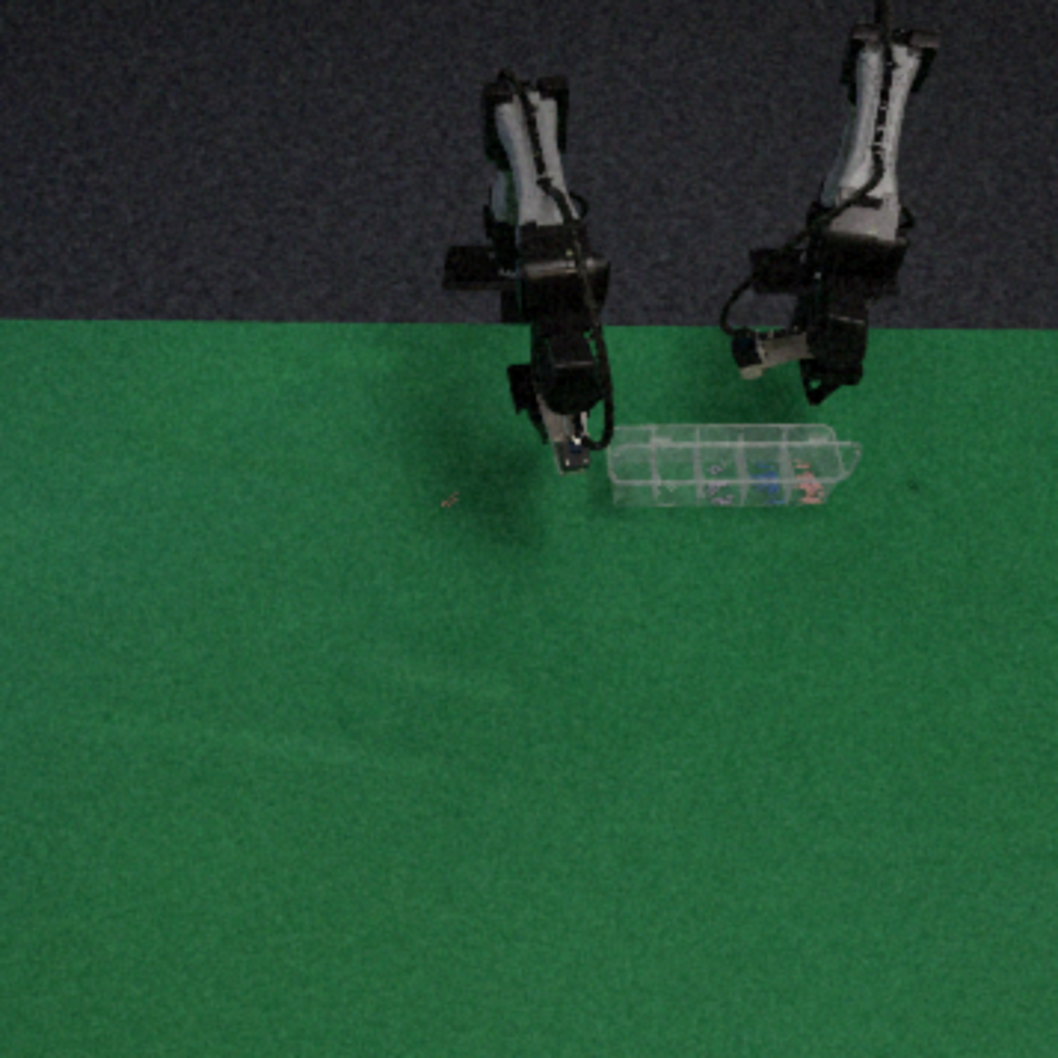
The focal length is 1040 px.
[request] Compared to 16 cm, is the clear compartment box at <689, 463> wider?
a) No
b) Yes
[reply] a) No
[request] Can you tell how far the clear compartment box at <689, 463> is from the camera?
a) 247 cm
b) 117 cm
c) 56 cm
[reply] b) 117 cm
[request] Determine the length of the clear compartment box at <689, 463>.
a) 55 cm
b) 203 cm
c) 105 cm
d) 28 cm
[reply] d) 28 cm
